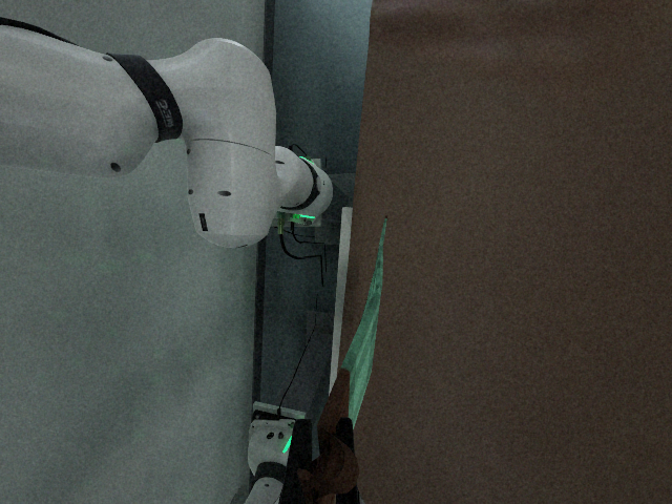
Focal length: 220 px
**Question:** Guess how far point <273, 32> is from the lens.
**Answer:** 122.7 cm.

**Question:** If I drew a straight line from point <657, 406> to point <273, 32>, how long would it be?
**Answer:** 200.0 cm.

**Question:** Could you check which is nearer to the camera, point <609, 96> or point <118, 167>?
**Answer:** Point <118, 167>.

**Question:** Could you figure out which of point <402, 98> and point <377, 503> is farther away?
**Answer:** Point <377, 503>.

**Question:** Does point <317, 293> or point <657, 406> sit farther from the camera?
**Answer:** Point <317, 293>.

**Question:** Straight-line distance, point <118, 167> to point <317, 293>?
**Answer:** 118.6 cm.

